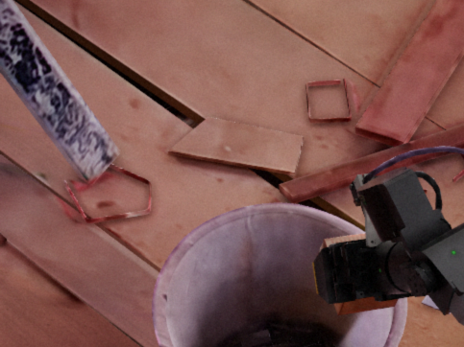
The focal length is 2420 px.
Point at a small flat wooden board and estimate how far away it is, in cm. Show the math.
Pixel: (269, 150)
Edge pixels: (187, 135), (299, 154)
Span in the image = √((299 − 187)² + (154 − 135)²) = 114 px
Actual span ≈ 15.0 cm
Distance = focal length × actual span / span in the image = 2420 × 15.0 / 114 = 318.4 cm
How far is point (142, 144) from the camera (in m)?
3.132
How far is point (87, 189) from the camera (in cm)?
307.9
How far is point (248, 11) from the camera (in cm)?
329.7
